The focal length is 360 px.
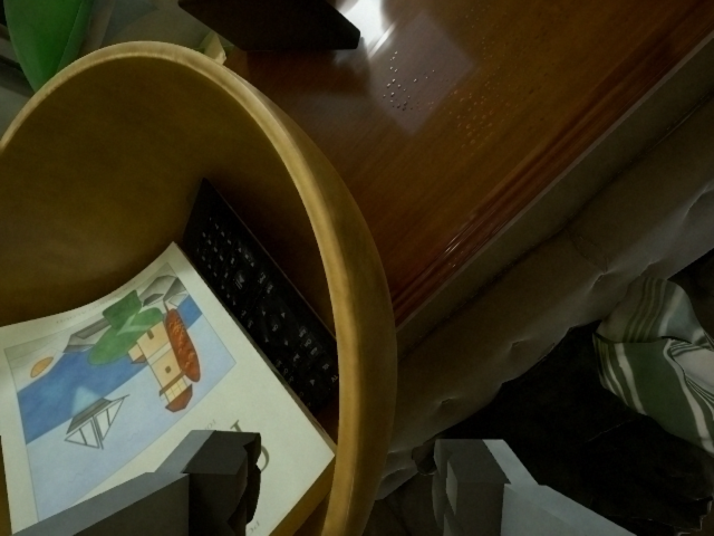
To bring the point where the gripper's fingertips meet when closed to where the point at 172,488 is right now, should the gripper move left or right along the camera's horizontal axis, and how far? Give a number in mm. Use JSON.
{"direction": "left", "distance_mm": 29}

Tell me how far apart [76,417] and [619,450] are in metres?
0.767

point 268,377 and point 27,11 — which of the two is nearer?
point 268,377

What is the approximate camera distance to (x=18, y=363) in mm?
208

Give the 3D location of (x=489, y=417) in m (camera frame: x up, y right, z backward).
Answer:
(-0.284, 0.252, -0.681)

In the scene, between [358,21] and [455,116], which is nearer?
[455,116]

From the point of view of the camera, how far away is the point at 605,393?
24.30 inches

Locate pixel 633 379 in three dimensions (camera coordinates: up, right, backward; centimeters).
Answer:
(-16.6, 41.4, -53.5)

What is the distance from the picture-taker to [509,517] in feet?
0.203

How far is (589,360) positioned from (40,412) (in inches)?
29.80

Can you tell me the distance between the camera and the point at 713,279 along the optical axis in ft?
2.169

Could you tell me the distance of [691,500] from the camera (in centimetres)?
55.9

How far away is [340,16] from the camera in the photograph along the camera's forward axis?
0.232 m

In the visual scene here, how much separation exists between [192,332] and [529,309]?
0.464 meters

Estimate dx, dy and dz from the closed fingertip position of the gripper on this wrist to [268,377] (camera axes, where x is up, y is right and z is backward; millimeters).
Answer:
(-8, -40, -87)

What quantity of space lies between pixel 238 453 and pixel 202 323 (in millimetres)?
153

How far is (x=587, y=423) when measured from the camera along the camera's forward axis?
61.9 cm

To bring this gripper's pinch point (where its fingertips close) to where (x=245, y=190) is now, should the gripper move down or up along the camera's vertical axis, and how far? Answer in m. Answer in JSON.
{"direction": "up", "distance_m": 0.096}

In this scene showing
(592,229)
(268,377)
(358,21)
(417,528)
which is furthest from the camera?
(417,528)

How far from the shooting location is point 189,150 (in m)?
0.220

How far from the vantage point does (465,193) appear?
21.4 centimetres

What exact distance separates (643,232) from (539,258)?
126 millimetres

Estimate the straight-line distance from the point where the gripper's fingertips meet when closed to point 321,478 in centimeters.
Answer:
7.3

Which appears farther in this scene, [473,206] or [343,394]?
[473,206]

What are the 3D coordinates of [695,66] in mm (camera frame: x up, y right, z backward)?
(260, 437, -460)

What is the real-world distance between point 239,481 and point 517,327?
0.533m

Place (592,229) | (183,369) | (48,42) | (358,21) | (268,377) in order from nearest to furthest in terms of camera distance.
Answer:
(268,377)
(183,369)
(358,21)
(48,42)
(592,229)
